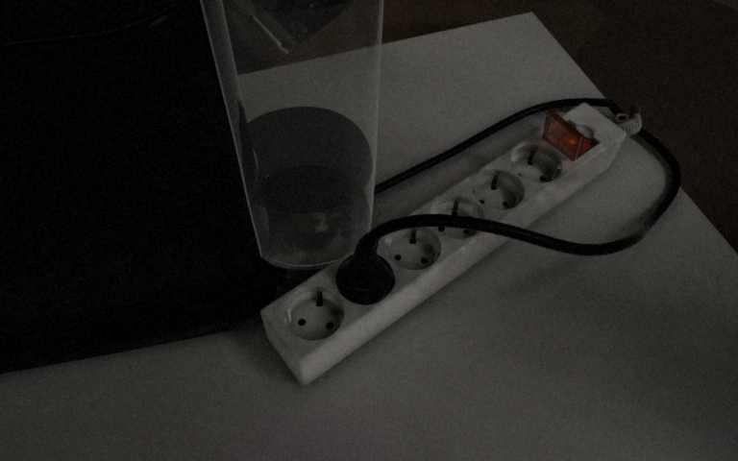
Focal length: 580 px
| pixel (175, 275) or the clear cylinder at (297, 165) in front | the clear cylinder at (297, 165) |
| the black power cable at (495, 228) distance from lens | 321 mm |
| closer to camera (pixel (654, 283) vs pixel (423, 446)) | pixel (423, 446) |
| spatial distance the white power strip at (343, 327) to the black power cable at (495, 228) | 116 mm |
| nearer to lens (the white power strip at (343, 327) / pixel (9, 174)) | pixel (9, 174) |
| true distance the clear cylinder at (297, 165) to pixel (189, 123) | 63 mm |
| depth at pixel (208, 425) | 371 mm |
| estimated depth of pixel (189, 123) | 278 mm |
